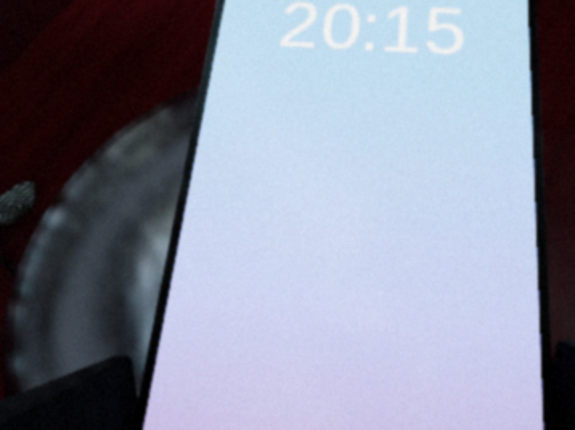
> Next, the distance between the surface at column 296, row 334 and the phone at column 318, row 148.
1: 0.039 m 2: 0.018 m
1
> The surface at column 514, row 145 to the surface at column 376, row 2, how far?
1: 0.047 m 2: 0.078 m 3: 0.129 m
1
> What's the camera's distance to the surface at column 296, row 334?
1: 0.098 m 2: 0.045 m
1
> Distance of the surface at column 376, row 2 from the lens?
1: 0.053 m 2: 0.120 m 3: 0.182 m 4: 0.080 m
2
